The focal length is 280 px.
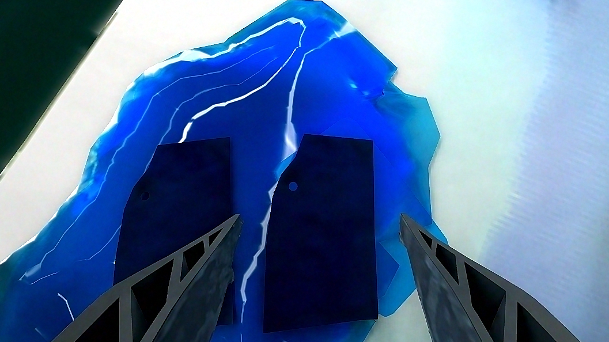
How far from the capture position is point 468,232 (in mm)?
130

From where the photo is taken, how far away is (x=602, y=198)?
128 millimetres

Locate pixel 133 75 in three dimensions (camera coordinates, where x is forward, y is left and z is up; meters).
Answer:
(0.158, 0.091, 0.052)

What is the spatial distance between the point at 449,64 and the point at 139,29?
6.84 inches

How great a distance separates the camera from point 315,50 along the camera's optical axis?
144 millimetres

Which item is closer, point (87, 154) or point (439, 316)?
point (439, 316)

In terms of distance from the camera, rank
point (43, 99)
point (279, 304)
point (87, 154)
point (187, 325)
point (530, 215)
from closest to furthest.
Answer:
point (187, 325) < point (279, 304) < point (530, 215) < point (87, 154) < point (43, 99)

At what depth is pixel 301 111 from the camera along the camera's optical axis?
0.131m

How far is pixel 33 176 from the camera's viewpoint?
149mm

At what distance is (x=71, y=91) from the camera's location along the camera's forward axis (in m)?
0.158

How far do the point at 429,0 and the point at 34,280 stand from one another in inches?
9.41

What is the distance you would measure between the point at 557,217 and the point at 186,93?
0.622ft

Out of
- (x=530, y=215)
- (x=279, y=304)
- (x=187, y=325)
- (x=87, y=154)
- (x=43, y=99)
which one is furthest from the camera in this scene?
(x=43, y=99)

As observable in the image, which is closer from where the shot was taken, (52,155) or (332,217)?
(332,217)

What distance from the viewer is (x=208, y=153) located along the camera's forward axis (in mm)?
127

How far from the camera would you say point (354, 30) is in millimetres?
153

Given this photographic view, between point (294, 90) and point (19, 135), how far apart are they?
0.169m

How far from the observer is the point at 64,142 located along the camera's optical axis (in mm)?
152

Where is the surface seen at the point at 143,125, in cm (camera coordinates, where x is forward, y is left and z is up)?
(14.5, 7.9, 2.3)

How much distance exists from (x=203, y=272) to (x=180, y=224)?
5.5 cm

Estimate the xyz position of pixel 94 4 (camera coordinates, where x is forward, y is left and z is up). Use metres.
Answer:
(0.194, 0.138, 0.111)

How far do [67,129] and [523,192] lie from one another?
23.1 centimetres

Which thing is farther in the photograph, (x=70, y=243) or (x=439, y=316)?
(x=70, y=243)
